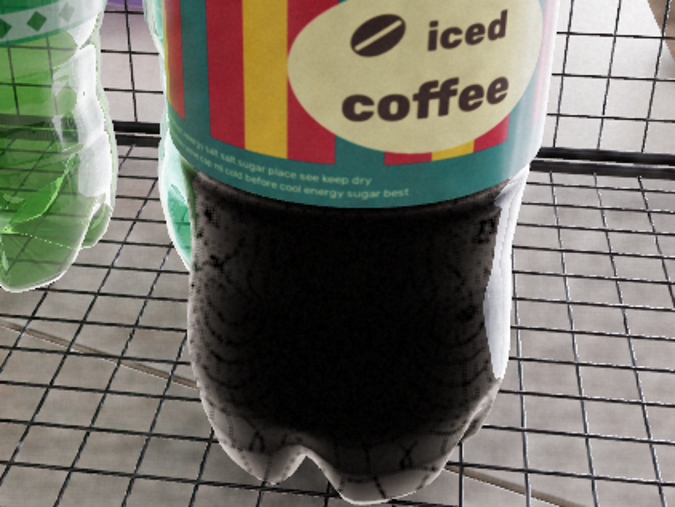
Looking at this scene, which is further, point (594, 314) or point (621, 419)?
point (594, 314)

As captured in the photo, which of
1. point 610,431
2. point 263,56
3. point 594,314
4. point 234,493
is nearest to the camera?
point 263,56

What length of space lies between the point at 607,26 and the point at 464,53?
0.35m

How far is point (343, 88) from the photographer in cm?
16.4

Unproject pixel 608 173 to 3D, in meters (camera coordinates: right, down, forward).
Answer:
(0.080, -0.024, 0.344)

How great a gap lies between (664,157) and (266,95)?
20.6 cm

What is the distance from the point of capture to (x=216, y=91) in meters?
0.17

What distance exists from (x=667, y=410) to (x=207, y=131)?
5.32 inches

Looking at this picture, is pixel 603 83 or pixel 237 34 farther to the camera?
pixel 603 83

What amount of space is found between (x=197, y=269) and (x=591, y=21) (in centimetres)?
33.8

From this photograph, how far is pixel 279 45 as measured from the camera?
0.535 feet

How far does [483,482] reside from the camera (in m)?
0.24

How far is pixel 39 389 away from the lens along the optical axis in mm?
259

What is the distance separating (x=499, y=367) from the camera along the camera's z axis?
211 millimetres

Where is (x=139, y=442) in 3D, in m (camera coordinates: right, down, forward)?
(-0.042, 0.040, 0.244)

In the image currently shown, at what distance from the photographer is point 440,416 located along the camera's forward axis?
0.660 ft

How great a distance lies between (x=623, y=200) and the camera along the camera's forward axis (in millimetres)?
350

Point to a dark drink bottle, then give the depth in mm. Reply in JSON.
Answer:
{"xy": [389, 295], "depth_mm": 186}
